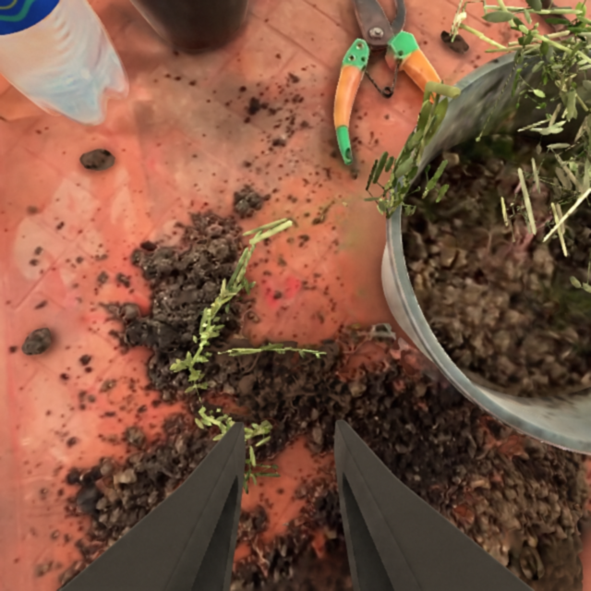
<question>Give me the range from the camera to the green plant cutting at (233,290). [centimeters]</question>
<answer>23.3</answer>
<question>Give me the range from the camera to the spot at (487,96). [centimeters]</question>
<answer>17.8</answer>
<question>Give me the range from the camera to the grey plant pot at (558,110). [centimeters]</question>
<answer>15.6</answer>
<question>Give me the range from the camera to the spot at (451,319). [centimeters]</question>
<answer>19.0</answer>
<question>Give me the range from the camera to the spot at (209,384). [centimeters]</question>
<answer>24.1</answer>
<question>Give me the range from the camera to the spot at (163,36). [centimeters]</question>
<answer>27.8</answer>
